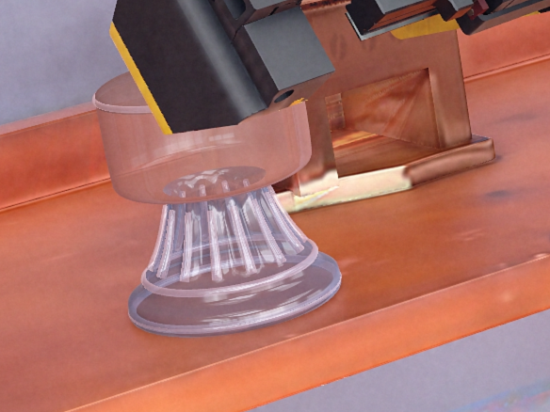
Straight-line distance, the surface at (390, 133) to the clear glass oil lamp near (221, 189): 19cm.
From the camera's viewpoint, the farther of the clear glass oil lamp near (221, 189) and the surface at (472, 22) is the clear glass oil lamp near (221, 189).
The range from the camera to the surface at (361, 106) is 85cm.
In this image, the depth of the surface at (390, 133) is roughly 84cm.
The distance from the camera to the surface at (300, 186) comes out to 78cm.
